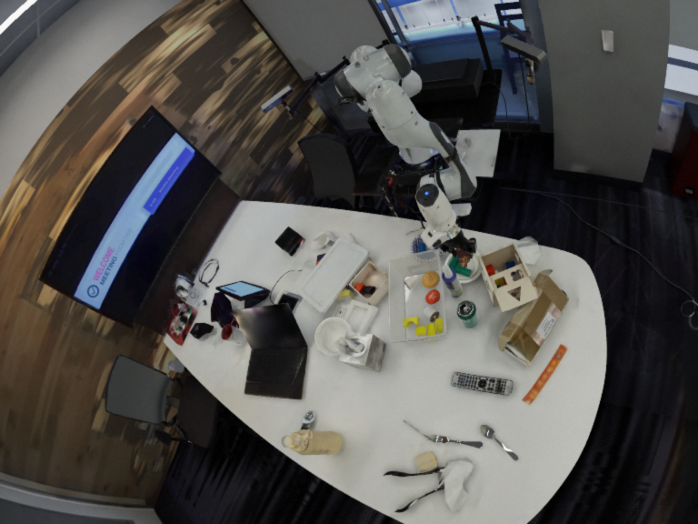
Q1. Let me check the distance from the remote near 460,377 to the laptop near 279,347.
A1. ~0.80 meters

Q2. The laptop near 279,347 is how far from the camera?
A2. ~1.34 meters

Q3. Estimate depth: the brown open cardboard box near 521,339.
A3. ~0.80 meters

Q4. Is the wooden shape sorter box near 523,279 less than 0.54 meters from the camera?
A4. No

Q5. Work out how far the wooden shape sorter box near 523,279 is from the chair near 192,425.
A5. ~2.11 meters

